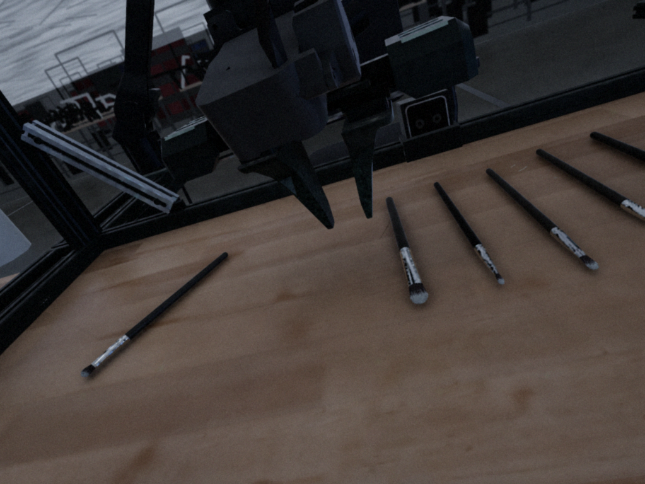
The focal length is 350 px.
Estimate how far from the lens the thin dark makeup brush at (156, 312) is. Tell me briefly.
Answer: Somewhere near 10.9 in.
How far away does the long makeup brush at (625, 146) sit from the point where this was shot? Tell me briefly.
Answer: 10.4 in or so.
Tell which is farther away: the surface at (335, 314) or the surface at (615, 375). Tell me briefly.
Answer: That's the surface at (335, 314).
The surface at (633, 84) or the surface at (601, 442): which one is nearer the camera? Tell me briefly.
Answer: That's the surface at (601, 442).
